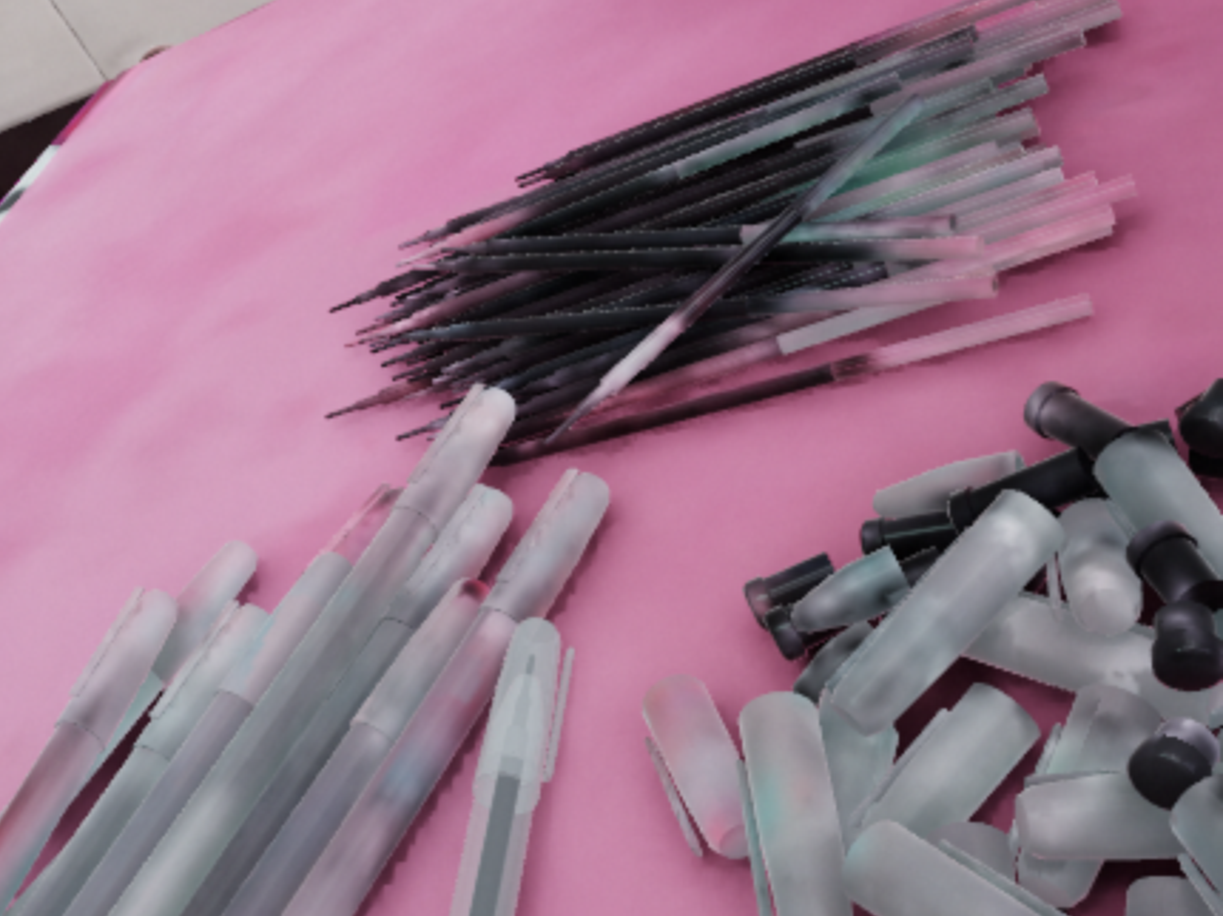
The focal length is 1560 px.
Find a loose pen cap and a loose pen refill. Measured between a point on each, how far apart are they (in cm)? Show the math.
Loose pen cap: pixel (792, 817), depth: about 19.6 cm
Loose pen refill: pixel (598, 240), depth: about 34.2 cm
Gap across the image: about 9.3 cm
Depth gap = 34.2 - 19.6 = 14.6 cm
Distance = sqrt(gap across the image^2 + depth gap^2) = sqrt(9.3^2 + 14.6^2) = 17.3 cm
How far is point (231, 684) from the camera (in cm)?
27.9
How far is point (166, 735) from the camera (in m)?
0.28
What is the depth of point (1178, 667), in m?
0.19
